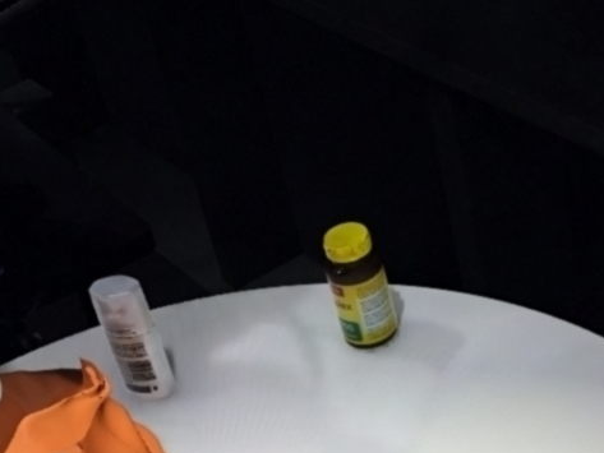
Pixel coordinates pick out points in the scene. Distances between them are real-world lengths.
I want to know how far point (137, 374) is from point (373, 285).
They're about 0.2 meters apart.

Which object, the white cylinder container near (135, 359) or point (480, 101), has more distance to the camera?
Point (480, 101) is farther.

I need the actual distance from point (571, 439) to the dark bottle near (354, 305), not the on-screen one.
It's about 0.2 meters.

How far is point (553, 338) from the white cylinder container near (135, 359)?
Somewhere around 0.4 meters.

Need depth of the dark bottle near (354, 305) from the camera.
Looks like 1.3 meters.

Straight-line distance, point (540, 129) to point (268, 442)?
Close to 1.2 meters.

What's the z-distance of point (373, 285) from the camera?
I'd estimate 1.3 meters.

